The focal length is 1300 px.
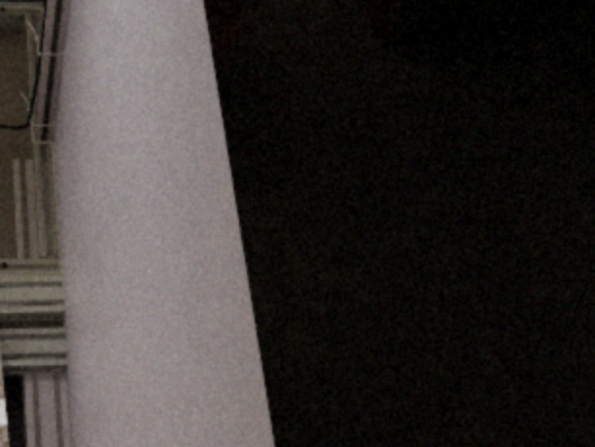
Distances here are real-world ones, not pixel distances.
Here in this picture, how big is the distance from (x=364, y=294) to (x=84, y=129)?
136.6 cm

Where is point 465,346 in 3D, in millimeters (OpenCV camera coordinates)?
(360, 266, 2833)

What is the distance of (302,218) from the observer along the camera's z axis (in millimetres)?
2925

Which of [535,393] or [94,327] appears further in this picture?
[535,393]

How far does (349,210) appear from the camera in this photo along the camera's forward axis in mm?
2967

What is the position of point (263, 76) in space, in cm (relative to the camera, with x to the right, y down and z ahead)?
(-8.2, -35.4, 313.4)

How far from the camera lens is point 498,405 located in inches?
109.08

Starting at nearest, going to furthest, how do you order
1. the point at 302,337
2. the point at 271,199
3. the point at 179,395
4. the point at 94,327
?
the point at 179,395
the point at 94,327
the point at 302,337
the point at 271,199

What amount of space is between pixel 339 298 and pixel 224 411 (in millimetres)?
1995

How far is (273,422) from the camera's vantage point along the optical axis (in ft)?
8.616

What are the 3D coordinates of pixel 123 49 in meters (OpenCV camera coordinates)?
(-0.170, -0.170, 1.257)

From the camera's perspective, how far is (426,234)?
2.979 m

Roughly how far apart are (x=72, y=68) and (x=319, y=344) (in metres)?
1.203

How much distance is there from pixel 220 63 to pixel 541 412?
40.30 inches

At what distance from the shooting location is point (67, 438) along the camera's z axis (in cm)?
173.8

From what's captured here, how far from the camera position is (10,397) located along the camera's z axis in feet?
5.926

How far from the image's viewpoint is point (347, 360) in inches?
108.14

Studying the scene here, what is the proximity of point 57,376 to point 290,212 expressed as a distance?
1209mm

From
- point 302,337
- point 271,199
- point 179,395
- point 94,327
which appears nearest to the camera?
point 179,395

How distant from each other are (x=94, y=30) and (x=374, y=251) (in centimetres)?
152.6

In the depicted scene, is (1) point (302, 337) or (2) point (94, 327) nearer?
(2) point (94, 327)

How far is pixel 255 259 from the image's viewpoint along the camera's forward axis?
2836mm
